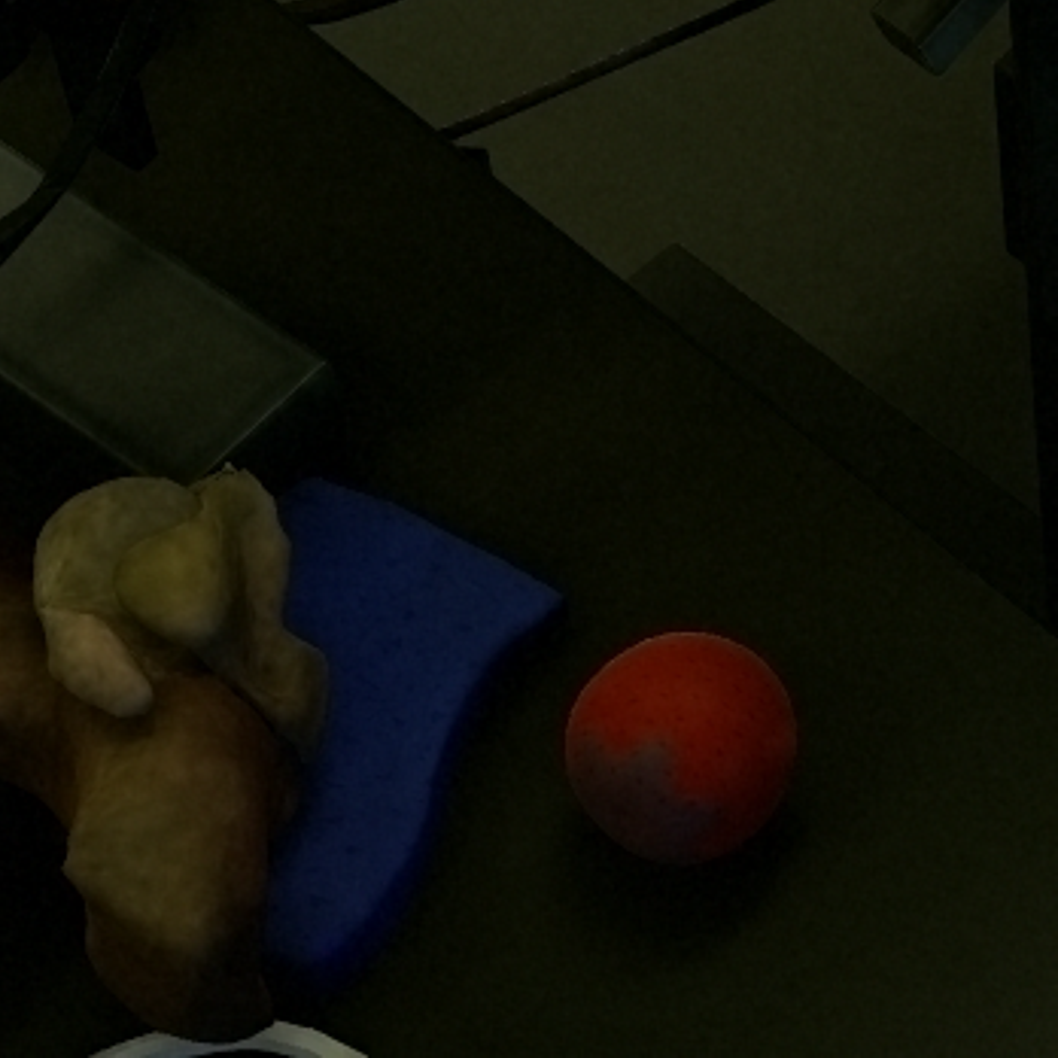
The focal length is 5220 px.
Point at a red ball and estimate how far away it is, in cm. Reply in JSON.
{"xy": [658, 782], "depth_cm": 108.2}
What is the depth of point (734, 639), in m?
1.148
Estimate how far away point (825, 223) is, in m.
2.147
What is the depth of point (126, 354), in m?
1.189
